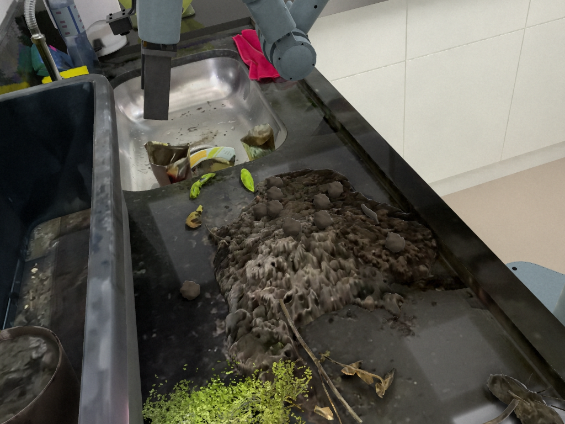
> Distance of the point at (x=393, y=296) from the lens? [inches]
20.9 in
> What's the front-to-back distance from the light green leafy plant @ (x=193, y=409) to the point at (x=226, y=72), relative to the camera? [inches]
32.5 in
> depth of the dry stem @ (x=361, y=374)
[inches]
18.0 in
